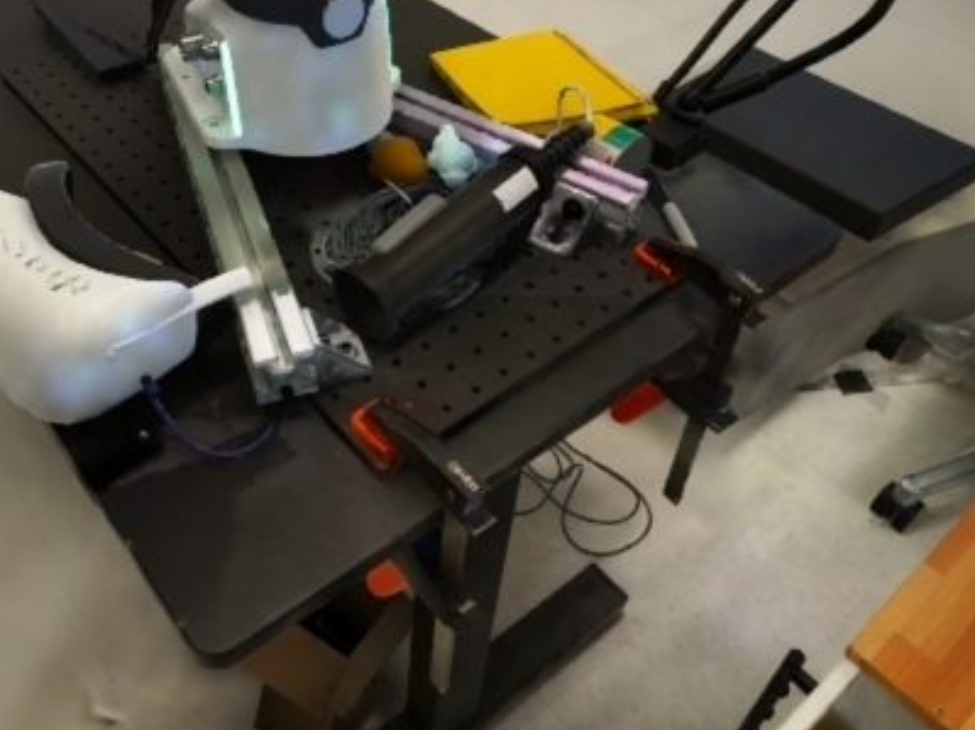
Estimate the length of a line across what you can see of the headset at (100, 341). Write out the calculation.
Real span ≈ 11.6 cm
Edge pixels: (54, 422), (150, 256)
Span in pixels = sqrt((150 - 54)^2 + (422 - 256)^2) = 192 px
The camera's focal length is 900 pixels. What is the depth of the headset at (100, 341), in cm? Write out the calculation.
Distance from the camera = focal length * real span / span in pixels = 900 * 11.6 / 192 = 54.4 cm
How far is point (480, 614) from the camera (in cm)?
57.6
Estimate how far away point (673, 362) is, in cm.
64.9
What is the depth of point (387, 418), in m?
0.542
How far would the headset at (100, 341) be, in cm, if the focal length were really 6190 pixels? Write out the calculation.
Distance from the camera = focal length * real span / span in pixels = 6190 * 11.6 / 192 = 374.0 cm
